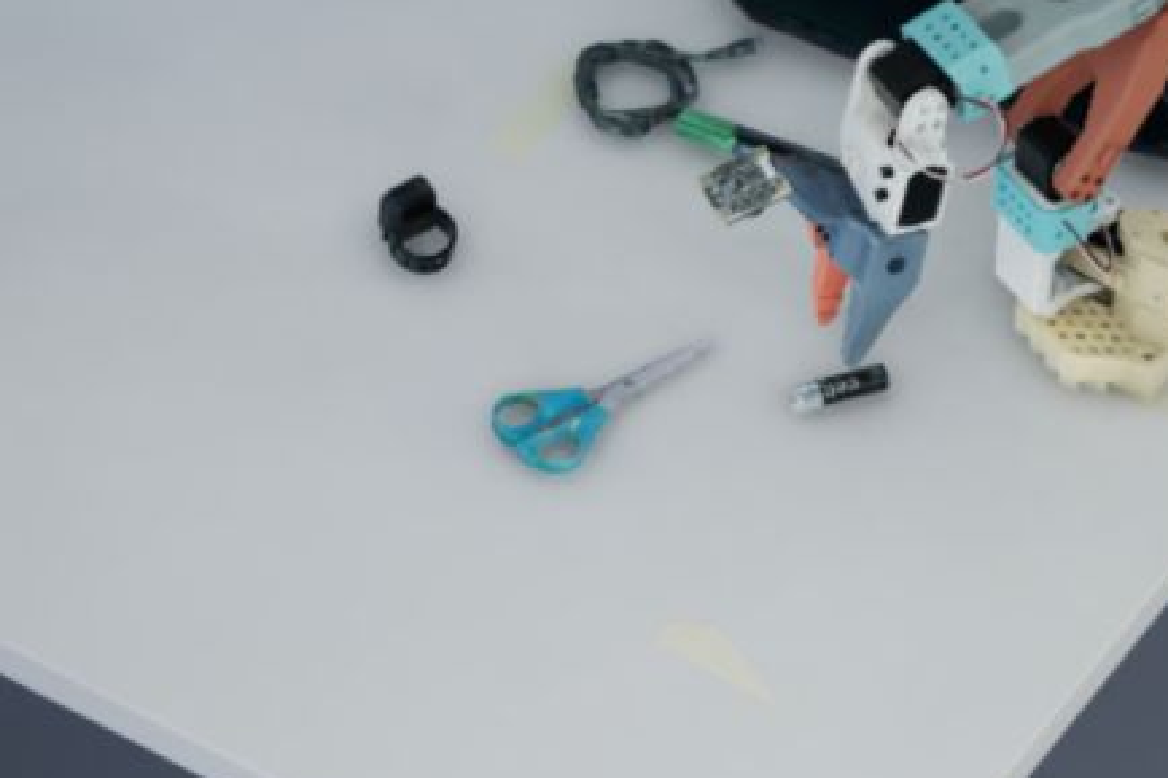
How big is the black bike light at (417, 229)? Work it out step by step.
Actual size ≈ 4.8 cm
Opposite edges: (394, 188), (439, 268)
Size in pixels = √((439 - 394)² + (268 - 188)²) = 92 px
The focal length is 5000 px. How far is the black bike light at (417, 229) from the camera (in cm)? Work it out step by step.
Depth = focal length × actual size / size in pixels = 5000 × 4.8 / 92 = 260.9 cm
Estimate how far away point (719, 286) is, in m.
2.62
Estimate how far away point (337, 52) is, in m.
2.75
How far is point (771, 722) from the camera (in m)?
2.39
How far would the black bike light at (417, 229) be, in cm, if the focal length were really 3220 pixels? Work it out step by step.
Depth = focal length × actual size / size in pixels = 3220 × 4.8 / 92 = 168.0 cm
